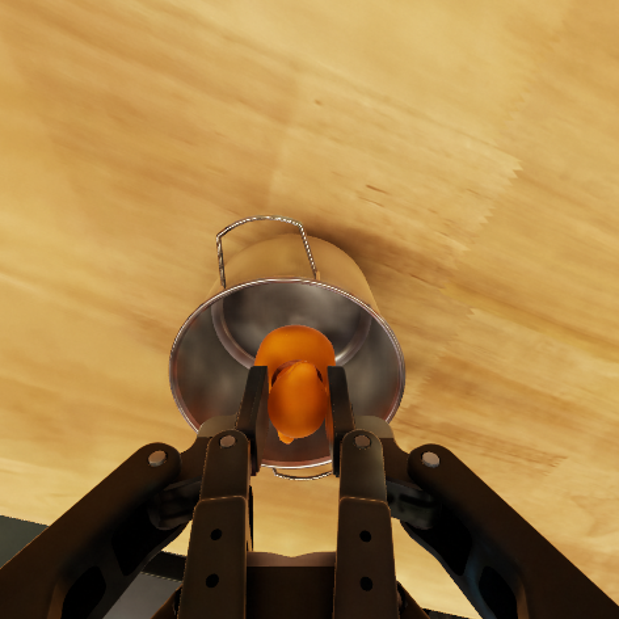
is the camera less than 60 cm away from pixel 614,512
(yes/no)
Yes.
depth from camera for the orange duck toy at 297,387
13.4 cm.
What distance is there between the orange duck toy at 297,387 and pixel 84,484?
24.0 cm.
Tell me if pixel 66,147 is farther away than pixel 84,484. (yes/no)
No.
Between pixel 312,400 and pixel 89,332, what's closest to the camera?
Pixel 312,400.
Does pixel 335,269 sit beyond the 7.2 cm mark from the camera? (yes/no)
Yes.
